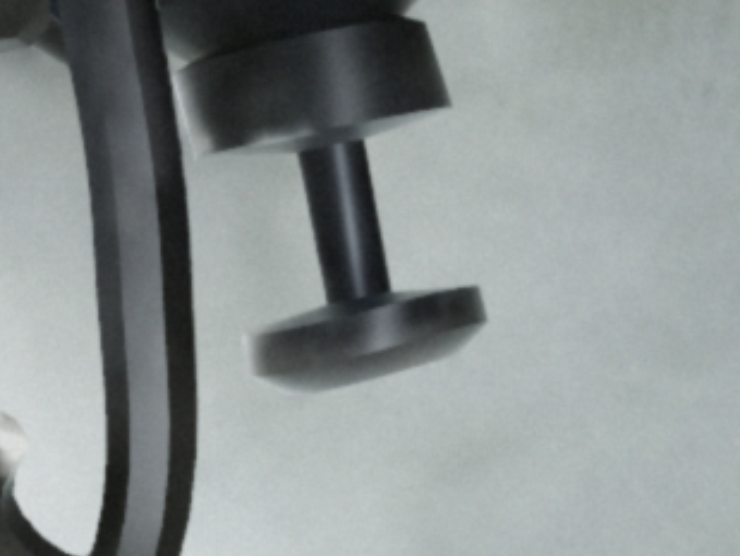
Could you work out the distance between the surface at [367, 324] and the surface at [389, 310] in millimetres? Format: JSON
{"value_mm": 2}

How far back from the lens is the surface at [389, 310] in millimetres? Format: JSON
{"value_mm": 66}

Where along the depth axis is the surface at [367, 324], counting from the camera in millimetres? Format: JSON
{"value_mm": 66}

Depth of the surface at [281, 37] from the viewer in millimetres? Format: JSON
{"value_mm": 62}

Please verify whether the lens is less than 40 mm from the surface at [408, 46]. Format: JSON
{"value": false}

